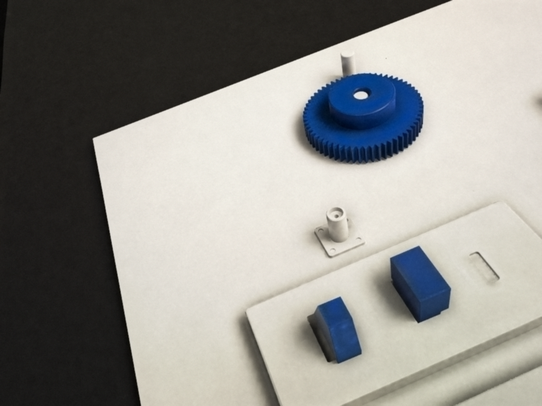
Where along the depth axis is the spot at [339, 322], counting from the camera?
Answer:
approx. 17.5cm
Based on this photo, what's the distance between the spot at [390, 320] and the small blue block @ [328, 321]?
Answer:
approx. 2.8cm
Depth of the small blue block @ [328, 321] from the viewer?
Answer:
approx. 17.6cm
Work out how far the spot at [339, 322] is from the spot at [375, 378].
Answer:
approx. 2.3cm
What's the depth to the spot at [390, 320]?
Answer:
approx. 19.0cm
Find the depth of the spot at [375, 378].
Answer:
approx. 17.7cm
